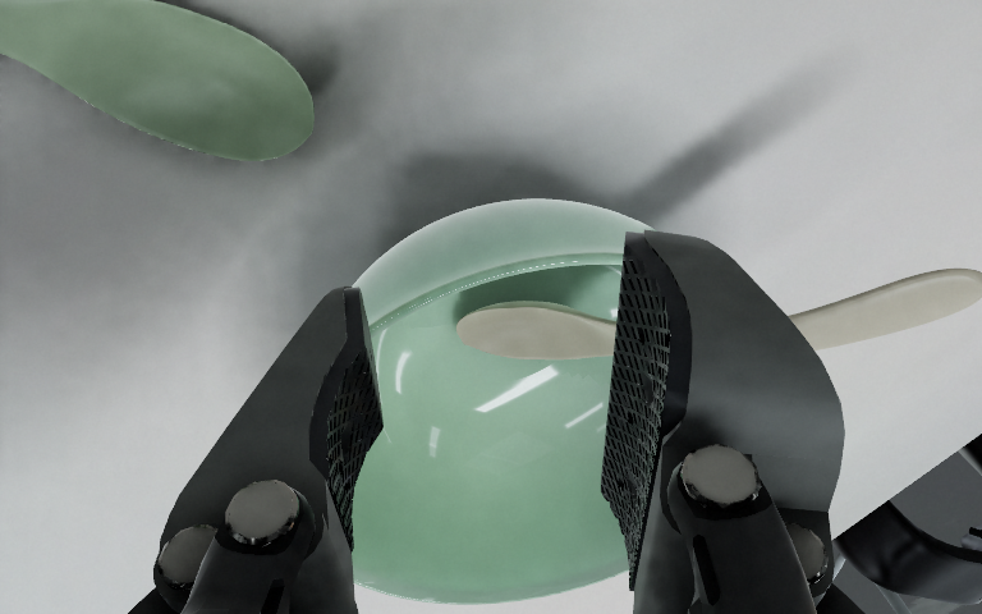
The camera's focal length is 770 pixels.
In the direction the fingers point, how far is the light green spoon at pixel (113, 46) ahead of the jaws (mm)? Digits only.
85
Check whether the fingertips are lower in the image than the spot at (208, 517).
No.
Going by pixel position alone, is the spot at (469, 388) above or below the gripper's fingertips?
Below.
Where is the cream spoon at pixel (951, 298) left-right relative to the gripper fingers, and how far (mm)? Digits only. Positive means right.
107
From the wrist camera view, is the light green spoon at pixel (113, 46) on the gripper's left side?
Yes.
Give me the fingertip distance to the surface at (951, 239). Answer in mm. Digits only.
246
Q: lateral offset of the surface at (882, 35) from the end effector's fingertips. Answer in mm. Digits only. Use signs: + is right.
120
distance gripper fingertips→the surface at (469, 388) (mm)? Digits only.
164
